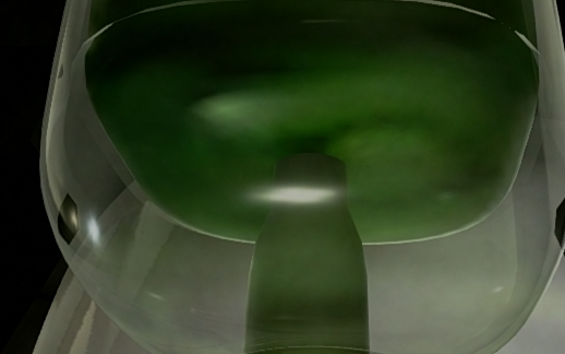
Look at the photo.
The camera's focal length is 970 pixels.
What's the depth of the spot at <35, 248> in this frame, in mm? 100 millimetres
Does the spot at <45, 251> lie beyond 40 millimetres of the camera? Yes
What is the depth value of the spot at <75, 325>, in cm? 25.0 centimetres
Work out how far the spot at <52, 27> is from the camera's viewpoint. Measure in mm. 325 millimetres
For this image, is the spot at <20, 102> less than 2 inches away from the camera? No
